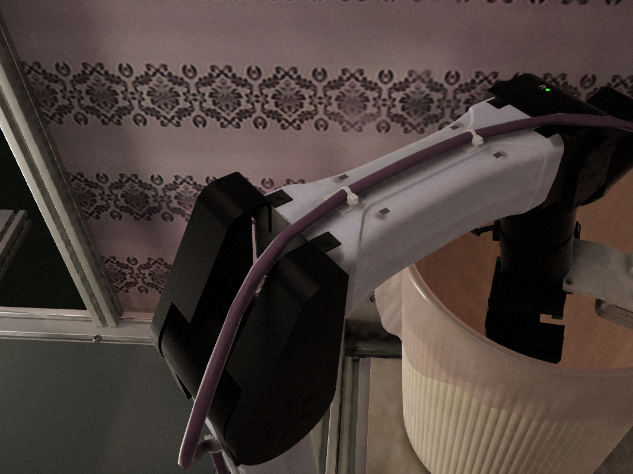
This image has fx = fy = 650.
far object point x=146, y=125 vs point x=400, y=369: point x=400, y=369
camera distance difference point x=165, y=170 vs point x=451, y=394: 0.141 metres
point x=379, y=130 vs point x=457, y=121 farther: point x=379, y=130
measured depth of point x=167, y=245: 0.775 metres
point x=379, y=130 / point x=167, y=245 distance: 0.302 metres
